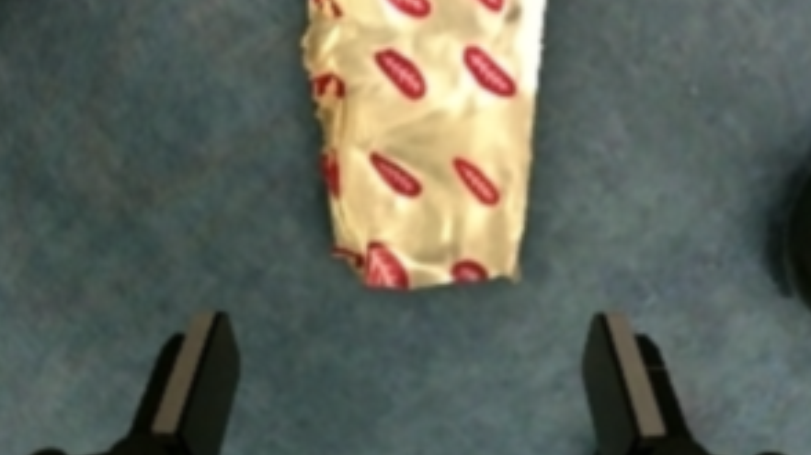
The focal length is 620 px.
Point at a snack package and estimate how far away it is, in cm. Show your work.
Pixel: (453, 158)
Endpoints: (304, 53), (537, 74)
Apparent size = sqrt((537 - 304)**2 + (74 - 53)**2) = 234 px
Real size ~ 8.0 cm
Distance from the camera = focal length * real size / apparent size = 620 * 8.0 / 234 = 21.2 cm
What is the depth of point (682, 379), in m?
0.274
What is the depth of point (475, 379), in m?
0.276
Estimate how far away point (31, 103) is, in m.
0.240
